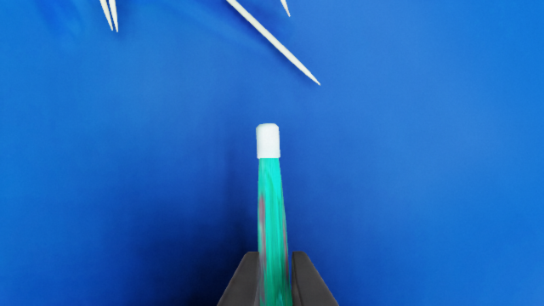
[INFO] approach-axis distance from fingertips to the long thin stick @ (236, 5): 0.08 meters.
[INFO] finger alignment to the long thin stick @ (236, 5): Left 0.01 meters, up 0.05 meters.
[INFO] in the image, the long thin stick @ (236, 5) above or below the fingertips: Above.
